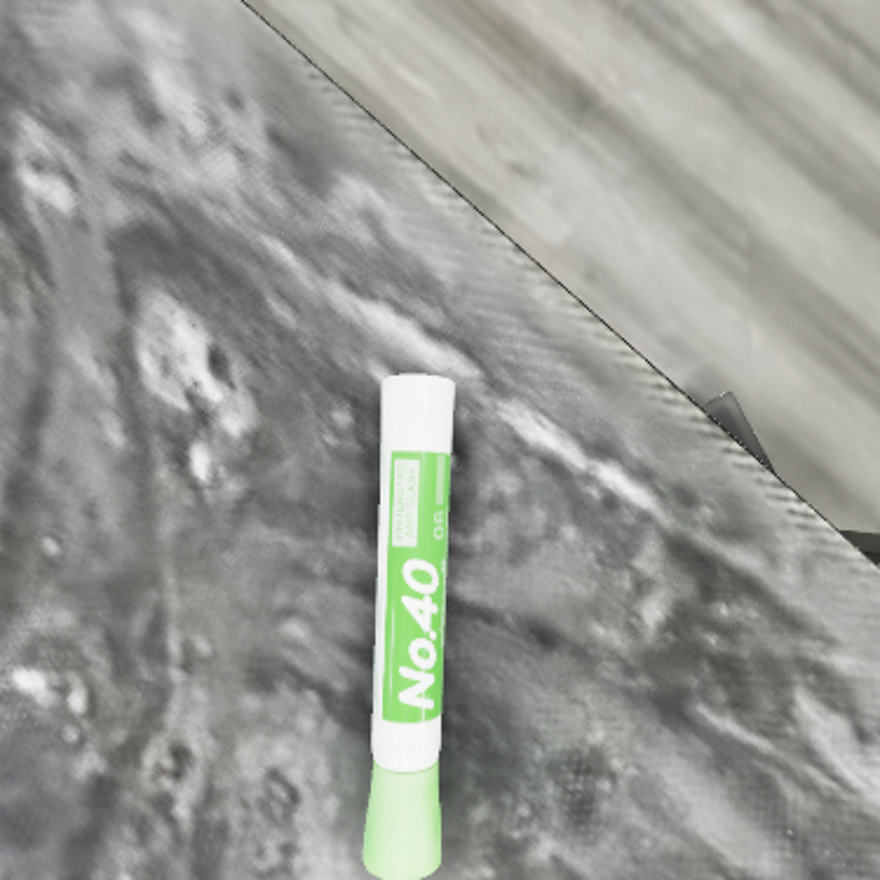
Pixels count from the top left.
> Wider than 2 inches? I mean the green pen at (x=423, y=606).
Nope
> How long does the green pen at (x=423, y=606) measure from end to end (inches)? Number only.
3.6
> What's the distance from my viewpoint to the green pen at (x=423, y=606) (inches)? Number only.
5.8
